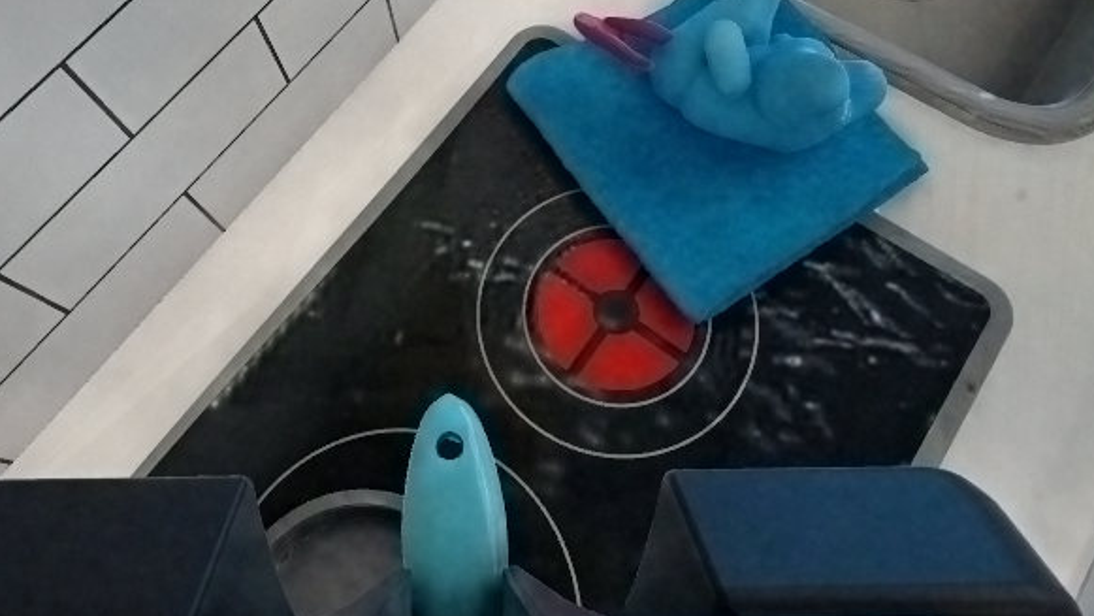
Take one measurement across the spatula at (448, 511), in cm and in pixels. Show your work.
True size ~ 1.9 cm
Endpoints: (402, 511), (504, 511)
Size in the image = 504 - 402 = 102 px
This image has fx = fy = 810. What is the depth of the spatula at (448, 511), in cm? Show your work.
Distance from the camera = focal length * true size / size in the image = 810 * 1.9 / 102 = 15.1 cm
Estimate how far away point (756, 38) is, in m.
0.265
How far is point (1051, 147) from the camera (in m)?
0.285
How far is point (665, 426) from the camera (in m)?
0.252
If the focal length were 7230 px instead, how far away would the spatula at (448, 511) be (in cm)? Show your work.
Distance from the camera = focal length * true size / size in the image = 7230 * 1.9 / 102 = 134.7 cm
